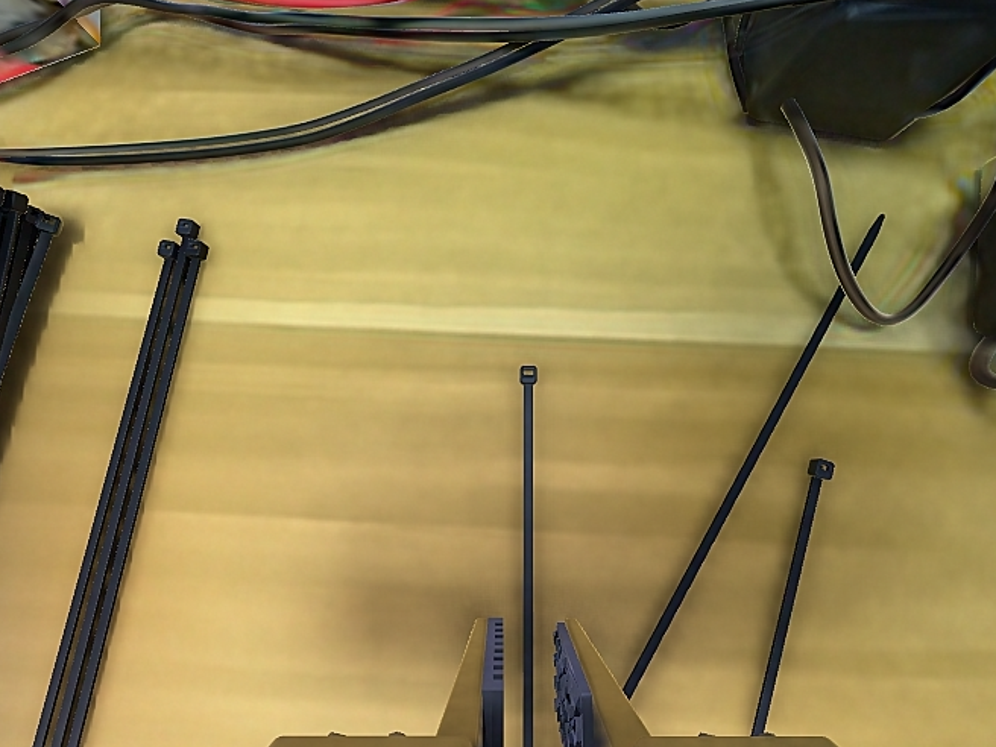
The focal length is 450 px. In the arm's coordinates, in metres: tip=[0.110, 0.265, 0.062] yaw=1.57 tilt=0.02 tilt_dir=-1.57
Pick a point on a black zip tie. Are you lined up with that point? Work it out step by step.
Black zip tie: pixel (526, 721)
Spot straight below the gripper: (525, 652)
Gap right in the picture ≈ 0.000 m
Gap up in the picture ≈ -0.018 m
Picture right, in the arm's axes = (cos(yaw), sin(yaw)) = (cos(1.57), sin(1.57)) = (0.001, 1.000)
Picture up, in the arm's axes = (-sin(yaw), cos(yaw)) = (-1.000, 0.001)
Move = gap right * picture right + gap up * picture up = 0.000 * (0.001, 1.000) + (-0.018) * (-1.000, 0.001) = (0.018, 0.000) m
Goal = tip + move = (0.110, 0.265) + (0.018, 0.000) = (0.128, 0.265) m
Distance to move = sqrt(0.018^2 + 0.000^2) = 0.018 m
Lined up (within 0.02 m)? 0.018 < 0.02, so yes
